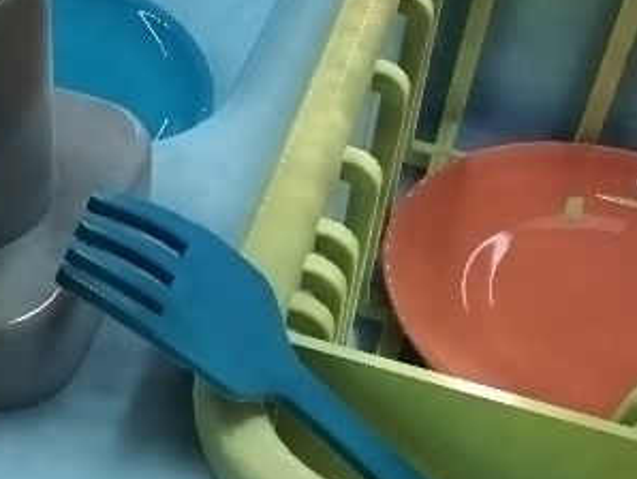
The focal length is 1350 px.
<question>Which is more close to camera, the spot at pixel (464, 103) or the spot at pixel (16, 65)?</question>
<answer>Should be the spot at pixel (16, 65).</answer>
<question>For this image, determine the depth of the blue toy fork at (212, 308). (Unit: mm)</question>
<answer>It's 173 mm away.</answer>
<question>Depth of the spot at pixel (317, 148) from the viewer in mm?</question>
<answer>Around 212 mm.</answer>
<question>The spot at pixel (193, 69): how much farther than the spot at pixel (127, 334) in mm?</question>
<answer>128 mm, approximately.</answer>
